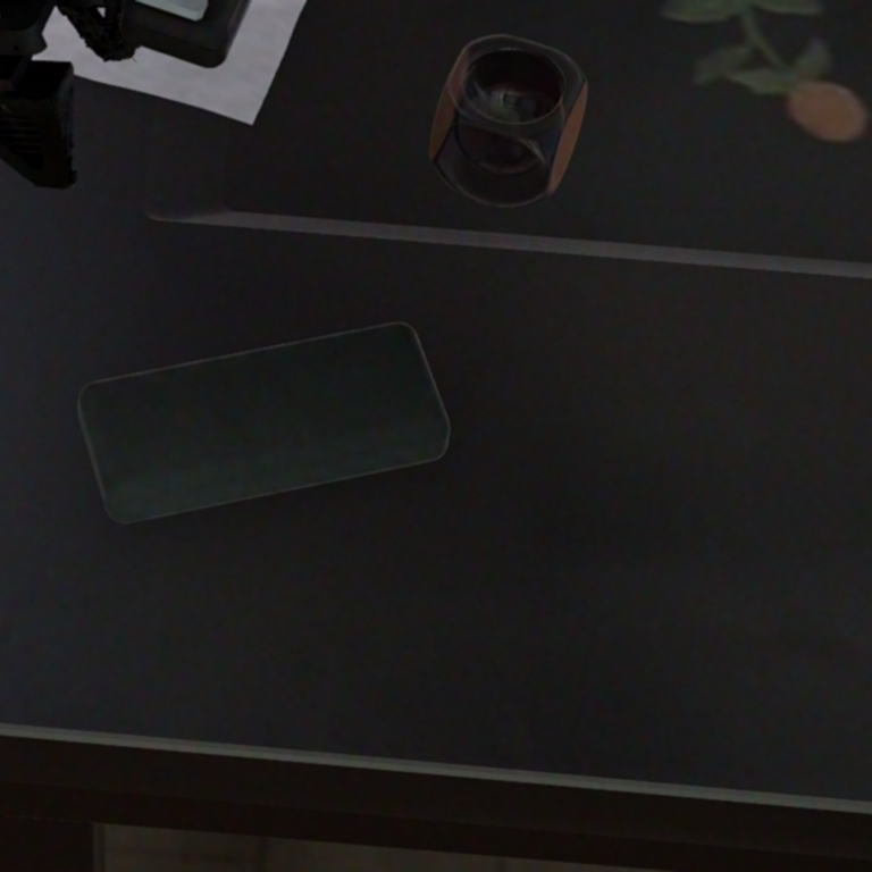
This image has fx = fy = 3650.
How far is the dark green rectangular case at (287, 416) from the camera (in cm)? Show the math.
Real size ≈ 15.6 cm
Edges: (89, 456), (435, 387)
Size in pixels = √((435 - 89)² + (456 - 387)²) = 353 px
Distance = focal length × real size / size in pixels = 3650 × 15.6 / 353 = 161.3 cm
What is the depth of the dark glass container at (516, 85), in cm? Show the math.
Real size ≈ 7.8 cm
Edges: (481, 204), (532, 42)
Size in pixels = √((532 - 481)² + (204 - 42)²) = 170 px
Distance = focal length × real size / size in pixels = 3650 × 7.8 / 170 = 167.5 cm
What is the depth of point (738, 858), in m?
1.66
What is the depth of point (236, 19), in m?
1.35
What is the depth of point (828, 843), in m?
1.55
